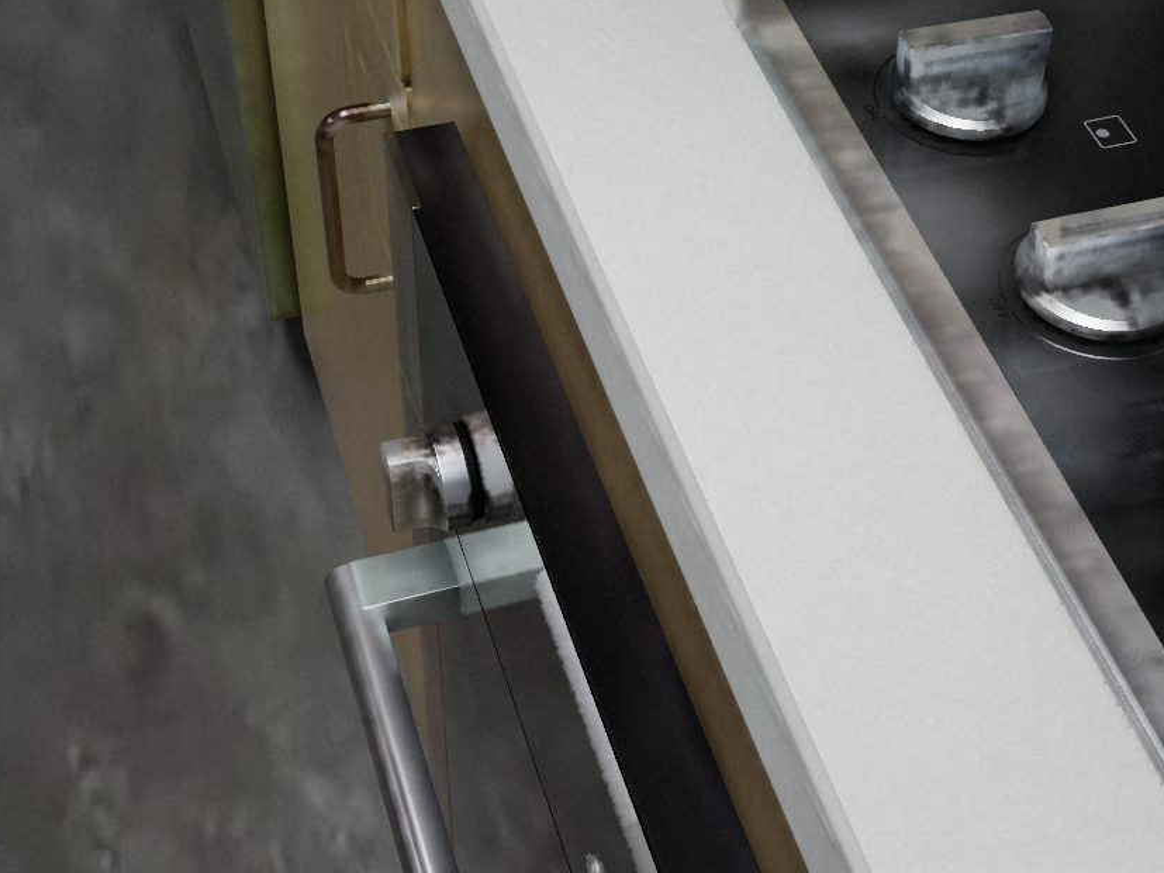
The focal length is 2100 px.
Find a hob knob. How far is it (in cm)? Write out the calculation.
Pixel: (985, 88)
Edges: (889, 93), (1044, 70)
Size in the image = sqrt((1044 - 889)**2 + (93 - 70)**2) = 157 px
Physical size ~ 4.1 cm
Distance = focal length * physical size / size in the image = 2100 * 4.1 / 157 = 54.8 cm
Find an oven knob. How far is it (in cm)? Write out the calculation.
Pixel: (427, 487)
Edges: (384, 485), (475, 470)
Size in the image = sqrt((475 - 384)**2 + (485 - 470)**2) = 92 px
Physical size ~ 3.2 cm
Distance = focal length * physical size / size in the image = 2100 * 3.2 / 92 = 73.0 cm
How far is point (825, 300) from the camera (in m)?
0.50
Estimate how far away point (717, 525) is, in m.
0.45
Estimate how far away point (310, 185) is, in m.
1.30
